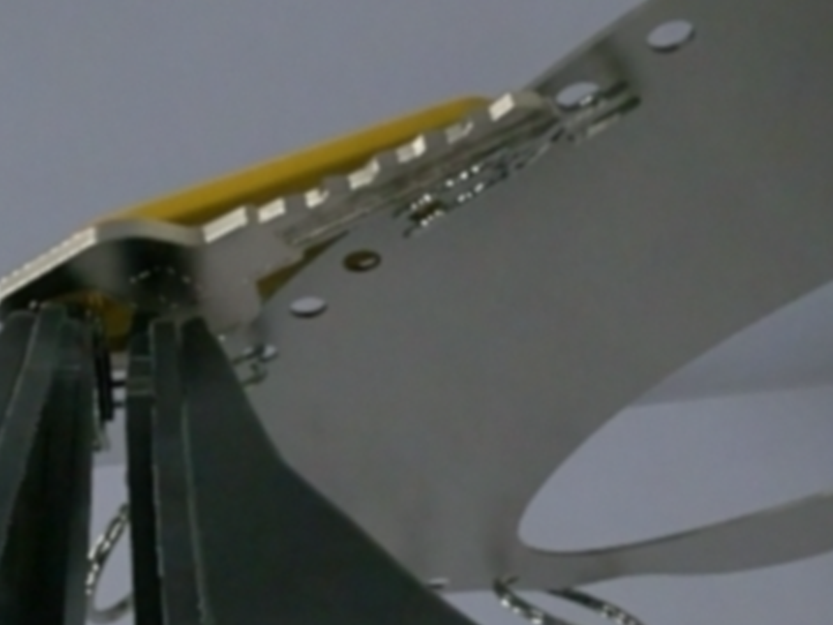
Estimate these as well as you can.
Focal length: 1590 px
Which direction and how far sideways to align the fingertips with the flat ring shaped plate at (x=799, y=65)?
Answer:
0.059 m to the right
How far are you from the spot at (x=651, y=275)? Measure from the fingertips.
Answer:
0.057 m
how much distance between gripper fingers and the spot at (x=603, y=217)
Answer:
0.048 m
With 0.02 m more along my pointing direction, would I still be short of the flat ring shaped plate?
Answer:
No
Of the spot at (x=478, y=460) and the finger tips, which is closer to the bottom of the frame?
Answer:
The spot at (x=478, y=460)
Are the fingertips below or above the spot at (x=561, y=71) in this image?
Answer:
Below
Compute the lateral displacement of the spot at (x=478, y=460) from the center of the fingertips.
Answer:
0.043 m to the right
